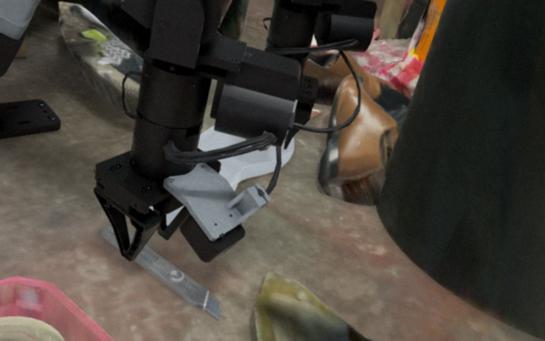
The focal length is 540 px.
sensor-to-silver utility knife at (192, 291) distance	530 mm
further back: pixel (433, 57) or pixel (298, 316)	pixel (433, 57)
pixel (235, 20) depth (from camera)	1004 mm
